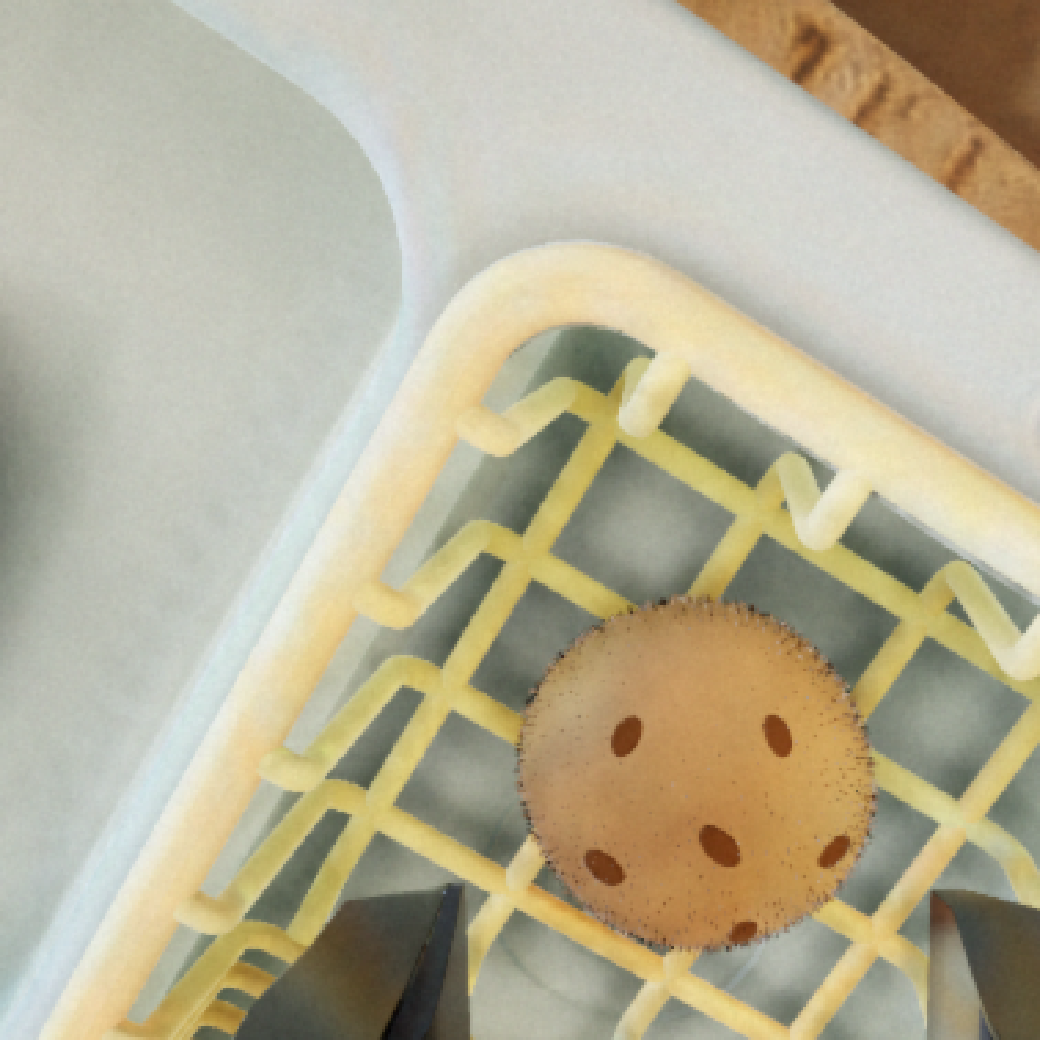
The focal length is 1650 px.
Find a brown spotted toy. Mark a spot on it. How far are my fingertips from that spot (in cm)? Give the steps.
Where the fingertips would meet: at (699, 981), depth ≈ 18.8 cm
Brown spotted toy: at (749, 744), depth ≈ 22.8 cm
Forward = object depth − fingertip depth = 22.8 − 18.8 = 4.0 cm
Right of the fingertips ≈ 0.7 cm
Down from the fingertips ≈ -2.7 cm
Total distance = √(forward² + right² + down²) = √(4.0² + 0.7² + (-2.7)²) = 4.9 cm
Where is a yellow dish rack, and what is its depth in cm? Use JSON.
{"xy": [392, 480], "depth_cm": 18.9}
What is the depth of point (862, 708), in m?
0.253
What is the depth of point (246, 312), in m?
0.247
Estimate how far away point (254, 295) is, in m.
0.246
